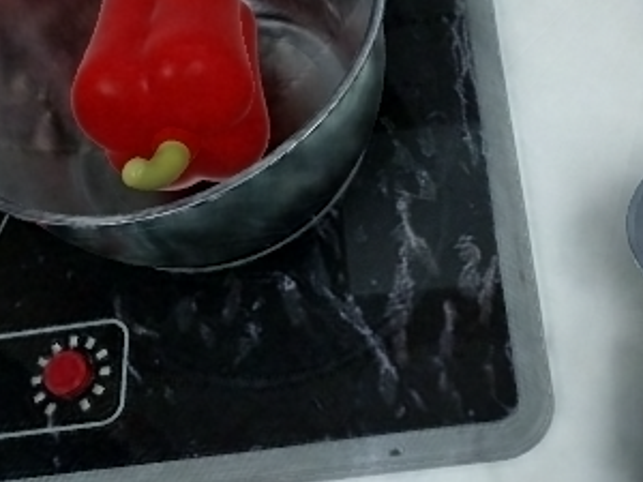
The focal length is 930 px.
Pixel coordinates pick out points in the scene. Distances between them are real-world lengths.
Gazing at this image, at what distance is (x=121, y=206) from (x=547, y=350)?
12.5 centimetres

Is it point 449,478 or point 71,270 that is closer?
point 449,478

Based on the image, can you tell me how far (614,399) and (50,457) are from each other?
13.8 centimetres

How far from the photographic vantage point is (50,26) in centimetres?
27.7

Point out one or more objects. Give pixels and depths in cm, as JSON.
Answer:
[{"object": "red capsicum", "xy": [170, 106], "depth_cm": 22.5}]

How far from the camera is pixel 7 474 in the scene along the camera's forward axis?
0.235 meters

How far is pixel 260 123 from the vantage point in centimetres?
24.1

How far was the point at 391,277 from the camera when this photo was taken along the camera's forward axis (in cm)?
23.3

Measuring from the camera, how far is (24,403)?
24.4cm

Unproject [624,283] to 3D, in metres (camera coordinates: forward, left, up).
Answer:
(0.220, -0.073, -0.010)

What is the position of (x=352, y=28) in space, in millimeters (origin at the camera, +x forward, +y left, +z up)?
(266, -9, 60)

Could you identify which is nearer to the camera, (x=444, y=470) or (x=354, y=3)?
(x=444, y=470)

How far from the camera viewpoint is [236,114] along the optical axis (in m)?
0.231

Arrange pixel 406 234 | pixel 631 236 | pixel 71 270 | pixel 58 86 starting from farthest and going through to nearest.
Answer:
1. pixel 58 86
2. pixel 71 270
3. pixel 406 234
4. pixel 631 236

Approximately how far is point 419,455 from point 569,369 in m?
0.041

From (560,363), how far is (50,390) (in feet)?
0.420

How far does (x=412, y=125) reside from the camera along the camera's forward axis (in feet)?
0.831

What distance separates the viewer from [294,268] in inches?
9.51
